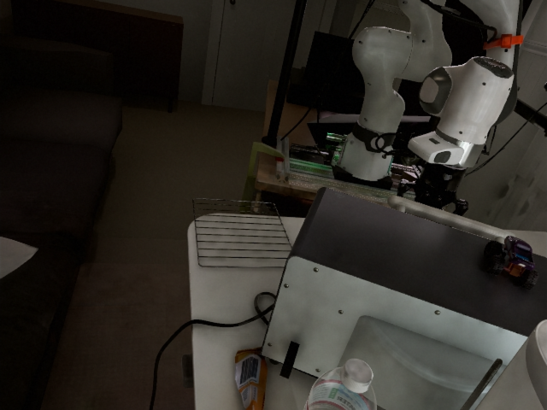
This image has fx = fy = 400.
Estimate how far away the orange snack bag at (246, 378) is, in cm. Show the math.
True size ≈ 4.2 cm
Opposite edges: (235, 378), (266, 378)
Apparent size = 266 − 235 = 31 px
Depth = focal length × true size ÷ apparent size = 400 × 4.2 ÷ 31 = 54.2 cm
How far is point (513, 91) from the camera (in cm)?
74.8
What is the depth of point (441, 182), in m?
0.741
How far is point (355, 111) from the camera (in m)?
1.828
